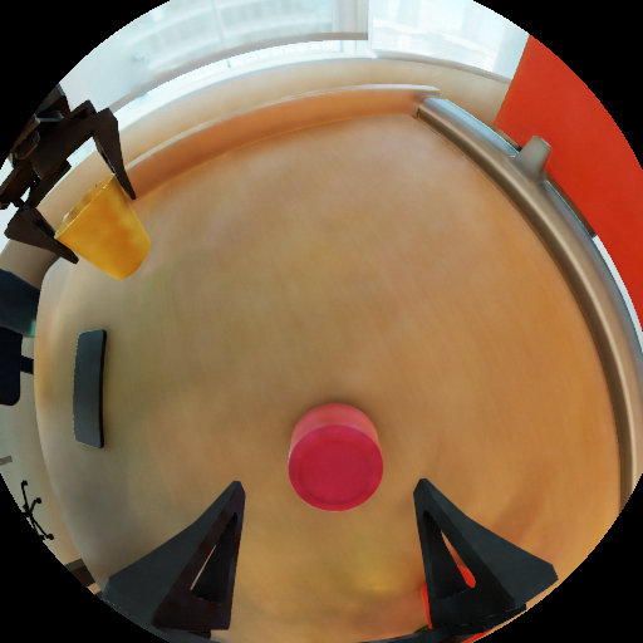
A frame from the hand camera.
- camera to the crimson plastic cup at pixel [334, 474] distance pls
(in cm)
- 11.5 cm
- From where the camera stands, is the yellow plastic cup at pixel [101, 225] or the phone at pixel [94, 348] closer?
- the yellow plastic cup
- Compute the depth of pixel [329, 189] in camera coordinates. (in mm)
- 289 mm
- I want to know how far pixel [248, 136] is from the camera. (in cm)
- 32.5 cm
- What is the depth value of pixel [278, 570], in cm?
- 15.0 cm
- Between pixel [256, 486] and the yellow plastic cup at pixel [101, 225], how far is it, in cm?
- 25.8 cm
